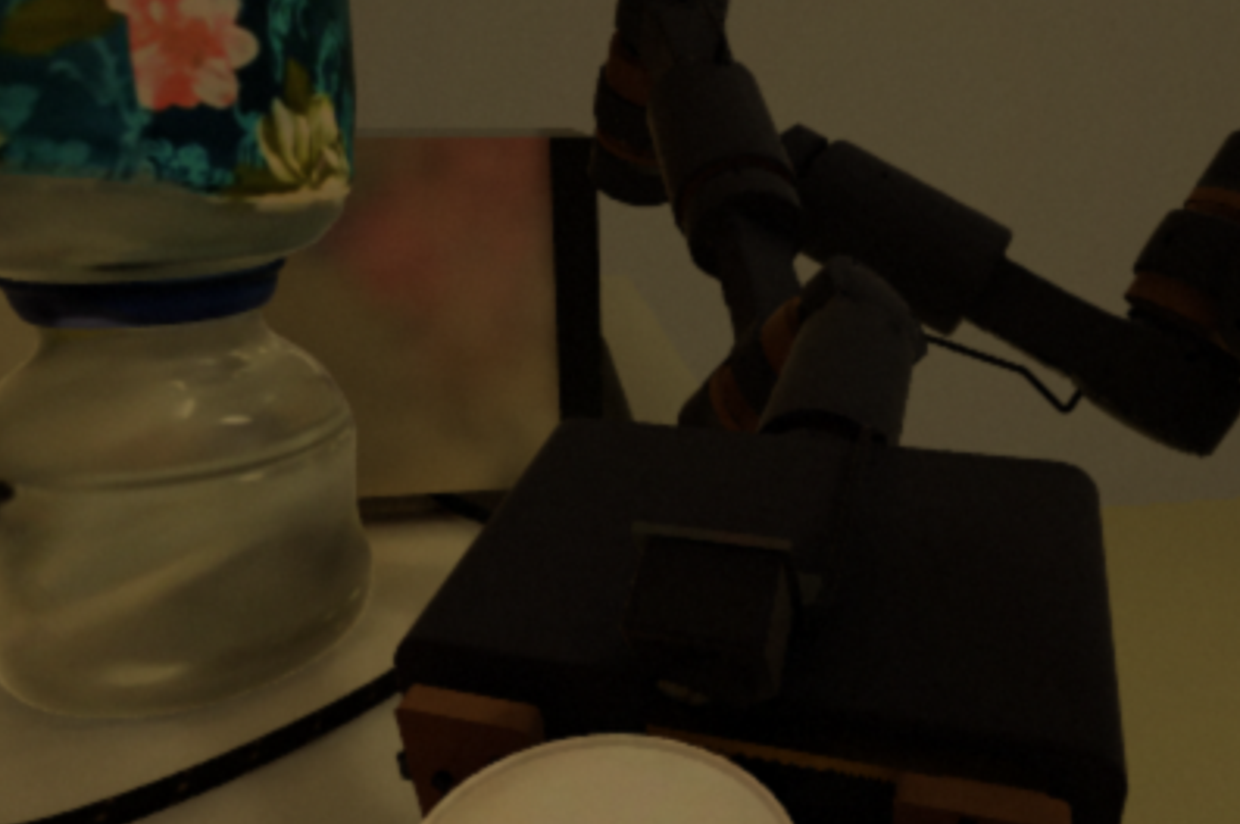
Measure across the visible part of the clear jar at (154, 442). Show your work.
Physical span ≈ 26.0 cm
Endpoints: (133, 281), (189, 707)
Apparent span = √((189 − 133)² + (707 − 281)²) = 430 px
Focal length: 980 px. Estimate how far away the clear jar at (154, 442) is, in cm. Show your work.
Depth = focal length × physical span ÷ apparent span = 980 × 26.0 ÷ 430 = 59.3 cm
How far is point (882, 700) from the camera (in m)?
0.17
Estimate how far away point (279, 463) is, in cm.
61.2
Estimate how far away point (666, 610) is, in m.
0.15
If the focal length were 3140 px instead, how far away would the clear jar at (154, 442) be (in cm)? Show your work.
Depth = focal length × physical span ÷ apparent span = 3140 × 26.0 ÷ 430 = 189.9 cm
